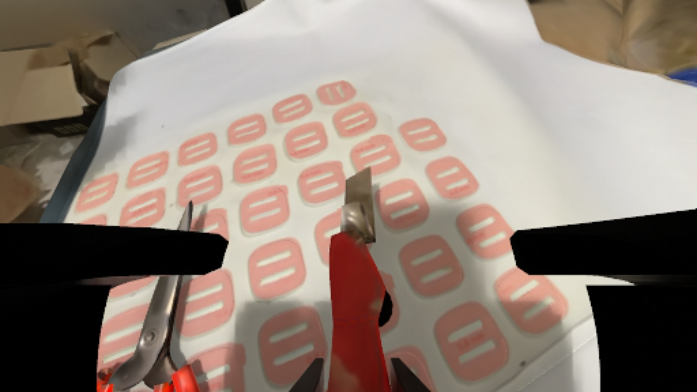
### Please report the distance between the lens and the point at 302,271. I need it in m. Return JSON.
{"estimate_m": 0.161}

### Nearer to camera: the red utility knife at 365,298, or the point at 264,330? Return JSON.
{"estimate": "red utility knife at 365,298"}

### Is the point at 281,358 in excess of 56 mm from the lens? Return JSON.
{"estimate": true}

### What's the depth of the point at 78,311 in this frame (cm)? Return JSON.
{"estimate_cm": 1.1}

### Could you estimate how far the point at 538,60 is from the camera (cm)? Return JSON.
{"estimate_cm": 26.9}

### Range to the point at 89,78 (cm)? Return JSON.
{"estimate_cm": 84.6}

